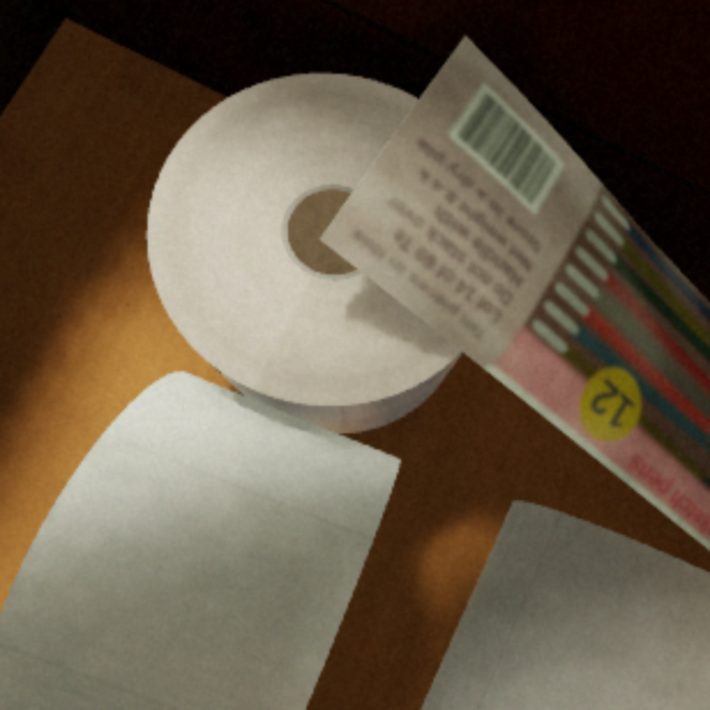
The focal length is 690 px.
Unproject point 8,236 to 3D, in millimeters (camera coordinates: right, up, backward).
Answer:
(-123, 43, -281)

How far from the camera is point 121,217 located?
0.28 metres

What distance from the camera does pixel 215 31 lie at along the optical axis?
9.81 inches

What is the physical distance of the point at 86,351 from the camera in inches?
10.69

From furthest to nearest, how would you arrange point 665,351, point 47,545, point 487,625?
point 665,351, point 487,625, point 47,545

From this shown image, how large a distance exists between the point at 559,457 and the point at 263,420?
0.13 m

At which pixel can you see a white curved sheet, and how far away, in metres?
[132, 644], 0.159 metres

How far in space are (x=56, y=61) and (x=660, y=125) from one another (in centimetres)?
23.4

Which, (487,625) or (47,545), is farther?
(487,625)

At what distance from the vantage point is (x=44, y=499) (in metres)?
0.26

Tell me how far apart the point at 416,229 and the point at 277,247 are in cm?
4.1

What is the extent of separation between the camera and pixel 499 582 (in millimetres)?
189

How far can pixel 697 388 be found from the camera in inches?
8.31

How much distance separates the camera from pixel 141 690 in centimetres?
16.0

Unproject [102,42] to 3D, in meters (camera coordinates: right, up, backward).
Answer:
(-0.095, 0.123, -0.297)

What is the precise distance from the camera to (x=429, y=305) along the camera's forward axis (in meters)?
0.18

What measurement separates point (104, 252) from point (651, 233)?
0.20 meters

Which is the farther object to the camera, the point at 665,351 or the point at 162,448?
the point at 665,351
